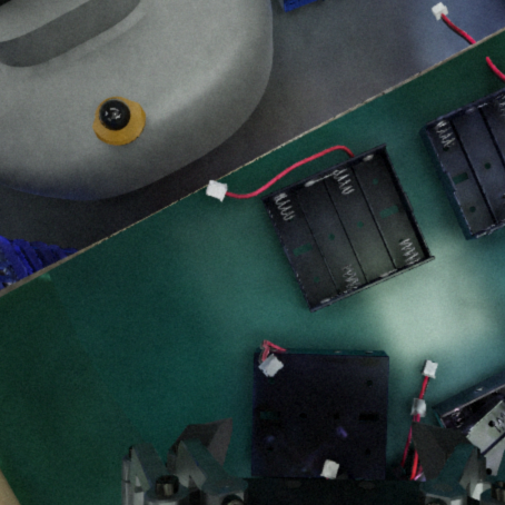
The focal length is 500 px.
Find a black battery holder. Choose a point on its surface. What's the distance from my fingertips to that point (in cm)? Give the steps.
Where the fingertips would meet: pixel (320, 423), depth ≈ 22.9 cm
Black battery holder: pixel (307, 370), depth ≈ 23.0 cm
Ahead = object depth - fingertip depth = 23.0 - 22.9 = 0.1 cm
Right of the fingertips ≈ -0.6 cm
Down from the fingertips ≈ -2.4 cm
Straight-line distance = sqrt(ahead^2 + right^2 + down^2) = sqrt(0.1^2 + (-0.6)^2 + (-2.4)^2) = 2.5 cm
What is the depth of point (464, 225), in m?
0.235
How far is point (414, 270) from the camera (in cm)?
24.4
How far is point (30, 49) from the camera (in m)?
0.633
